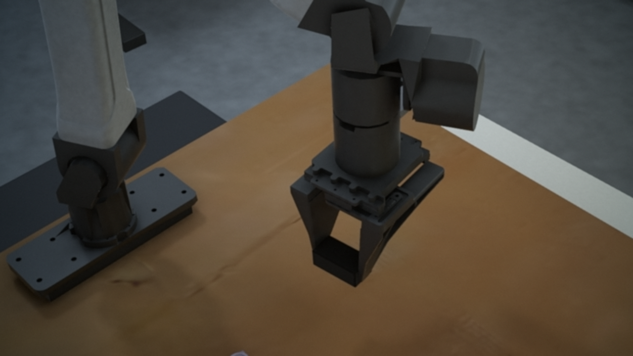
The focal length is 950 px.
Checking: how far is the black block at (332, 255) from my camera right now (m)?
I'd estimate 0.87 m.
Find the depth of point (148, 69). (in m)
It's 2.54 m away.
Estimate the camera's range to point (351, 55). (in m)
0.72 m, roughly.
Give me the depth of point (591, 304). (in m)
Estimated at 0.93 m.
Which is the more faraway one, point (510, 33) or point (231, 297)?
Point (510, 33), I'd say.
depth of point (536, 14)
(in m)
Roughly 2.68 m from the viewpoint.
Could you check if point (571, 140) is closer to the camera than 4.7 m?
Yes.
